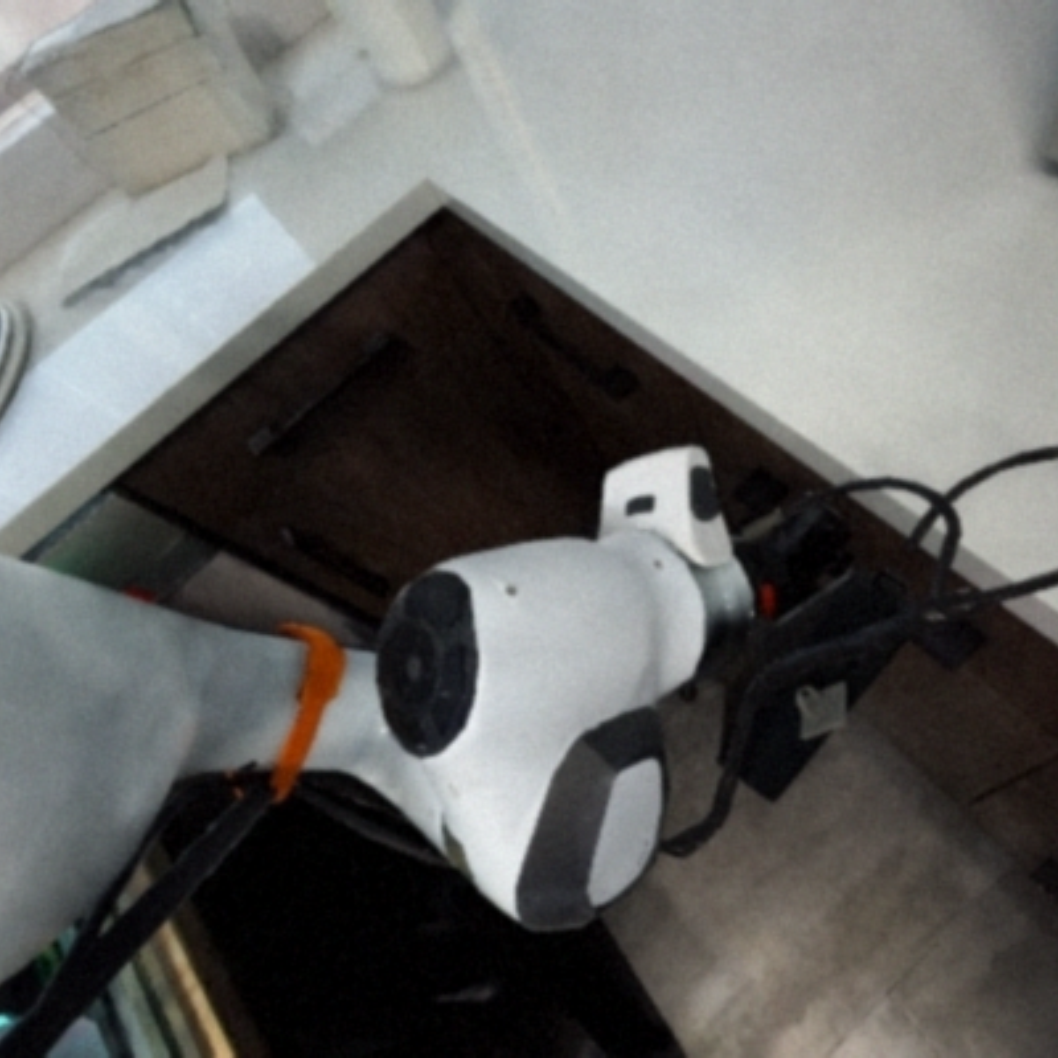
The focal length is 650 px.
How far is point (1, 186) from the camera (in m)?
0.952
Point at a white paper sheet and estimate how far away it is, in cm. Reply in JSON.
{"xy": [154, 210], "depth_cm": 92.4}
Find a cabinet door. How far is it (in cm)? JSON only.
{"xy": [421, 472], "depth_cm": 101.6}
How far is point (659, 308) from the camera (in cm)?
53.1
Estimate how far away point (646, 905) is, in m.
1.114
